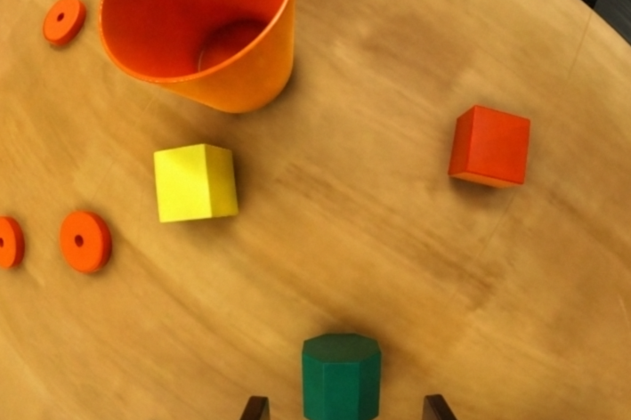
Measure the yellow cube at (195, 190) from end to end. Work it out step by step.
Real size ≈ 3.4 cm
Opposite edges: (191, 145), (199, 218)
Apparent size = √((199 − 191)² + (218 − 145)²) = 73 px
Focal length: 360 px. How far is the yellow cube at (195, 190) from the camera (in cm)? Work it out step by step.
Distance = focal length × real size ÷ apparent size = 360 × 3.4 ÷ 73 = 16.8 cm
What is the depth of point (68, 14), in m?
0.186
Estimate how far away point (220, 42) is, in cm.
18.9
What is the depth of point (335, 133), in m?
0.186
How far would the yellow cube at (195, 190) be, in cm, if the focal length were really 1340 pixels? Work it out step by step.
Distance = focal length × real size ÷ apparent size = 1340 × 3.4 ÷ 73 = 62.4 cm
